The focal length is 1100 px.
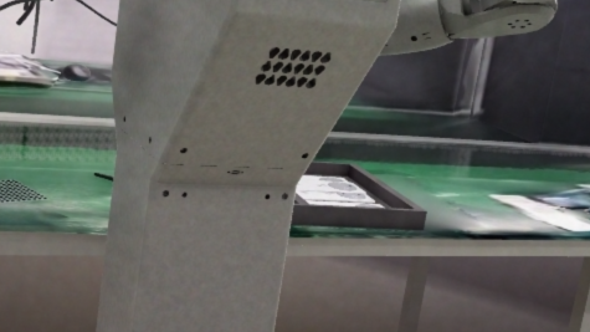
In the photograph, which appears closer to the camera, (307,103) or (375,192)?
(307,103)

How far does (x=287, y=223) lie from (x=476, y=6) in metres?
0.608

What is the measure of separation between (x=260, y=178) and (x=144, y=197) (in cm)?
13.6

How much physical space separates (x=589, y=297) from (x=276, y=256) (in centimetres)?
139.6

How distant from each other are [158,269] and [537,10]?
2.457 ft

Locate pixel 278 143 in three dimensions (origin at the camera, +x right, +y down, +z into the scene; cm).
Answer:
(-1.8, -2.5, 123.7)

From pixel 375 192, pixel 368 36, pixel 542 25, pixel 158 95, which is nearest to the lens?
pixel 368 36

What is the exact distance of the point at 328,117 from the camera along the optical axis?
1.219 metres

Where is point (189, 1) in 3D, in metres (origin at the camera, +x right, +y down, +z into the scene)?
(-0.111, -0.172, 1.152)

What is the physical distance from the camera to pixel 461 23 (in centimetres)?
171.7

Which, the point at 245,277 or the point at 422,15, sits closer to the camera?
the point at 245,277

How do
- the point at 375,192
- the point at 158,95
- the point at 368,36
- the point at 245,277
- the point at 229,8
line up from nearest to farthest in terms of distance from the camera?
the point at 229,8
the point at 368,36
the point at 158,95
the point at 245,277
the point at 375,192

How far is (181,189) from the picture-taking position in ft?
4.126

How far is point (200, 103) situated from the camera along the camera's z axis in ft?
3.757

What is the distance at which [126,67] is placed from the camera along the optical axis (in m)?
1.346

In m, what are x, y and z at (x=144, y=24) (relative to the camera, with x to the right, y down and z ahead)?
(-0.176, -0.166, 1.286)

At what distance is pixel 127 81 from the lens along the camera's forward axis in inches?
52.73

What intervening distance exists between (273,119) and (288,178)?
0.121 metres

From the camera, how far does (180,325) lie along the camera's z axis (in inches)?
51.37

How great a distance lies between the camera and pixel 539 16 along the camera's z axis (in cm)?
168.1

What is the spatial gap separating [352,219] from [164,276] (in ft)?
1.960

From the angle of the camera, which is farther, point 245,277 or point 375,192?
point 375,192

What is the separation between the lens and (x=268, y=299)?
1.346m
